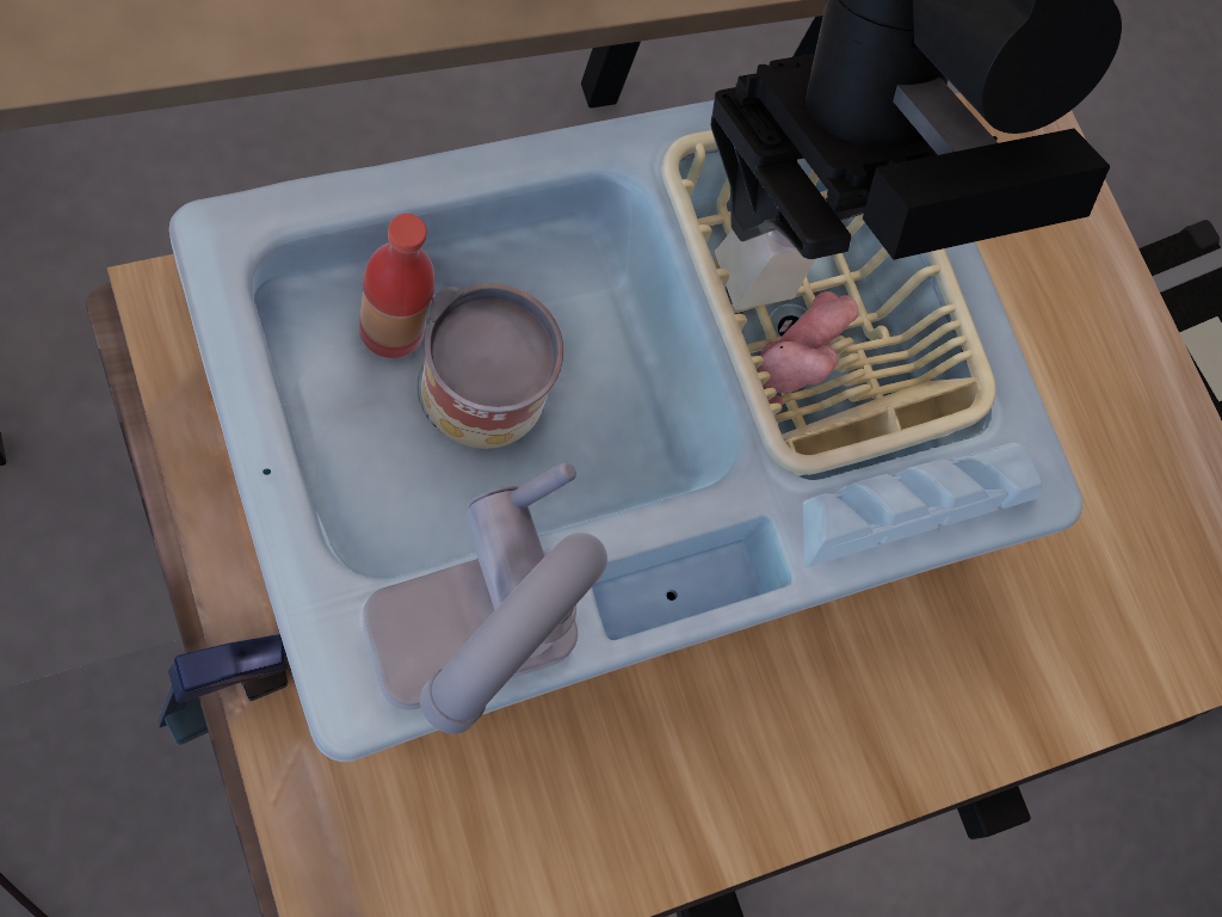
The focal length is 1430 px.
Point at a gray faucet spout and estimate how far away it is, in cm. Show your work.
Location: (470, 665)
Edge pixels: (430, 723), (601, 542)
Apparent size = √((601 − 430)² + (723 − 542)²) = 249 px
Real size ≈ 8.5 cm
Distance = focal length × real size ÷ apparent size = 1430 × 8.5 ÷ 249 = 48.8 cm
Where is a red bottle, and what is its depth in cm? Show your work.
Location: (401, 328)
Edge pixels: (362, 282), (434, 289)
Apparent size = √((434 − 362)² + (289 − 282)²) = 72 px
Real size ≈ 3.3 cm
Distance = focal length × real size ÷ apparent size = 1430 × 3.3 ÷ 72 = 65.5 cm
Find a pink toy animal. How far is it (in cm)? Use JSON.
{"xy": [803, 343], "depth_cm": 72.8}
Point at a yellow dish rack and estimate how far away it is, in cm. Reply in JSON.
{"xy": [914, 411], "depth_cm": 75.3}
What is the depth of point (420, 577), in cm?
62.2
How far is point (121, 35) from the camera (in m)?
0.813
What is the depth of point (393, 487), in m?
0.702
